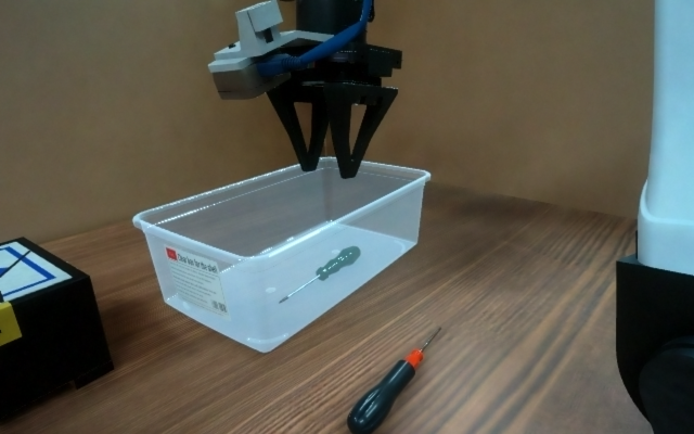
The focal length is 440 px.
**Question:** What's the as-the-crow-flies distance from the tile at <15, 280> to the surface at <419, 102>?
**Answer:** 70.7 cm.

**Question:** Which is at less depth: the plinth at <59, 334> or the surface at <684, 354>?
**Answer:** The surface at <684, 354>.

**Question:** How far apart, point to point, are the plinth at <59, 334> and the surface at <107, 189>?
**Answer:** 40.7 cm.

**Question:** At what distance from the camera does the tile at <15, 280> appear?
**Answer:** 33.2 cm.

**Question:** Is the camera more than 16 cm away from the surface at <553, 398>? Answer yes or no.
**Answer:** Yes.

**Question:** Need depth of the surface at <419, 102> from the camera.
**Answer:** 85.2 cm.

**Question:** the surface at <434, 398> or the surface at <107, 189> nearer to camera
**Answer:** The surface at <434, 398>.

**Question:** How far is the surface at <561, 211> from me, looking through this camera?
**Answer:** 70.4 cm.

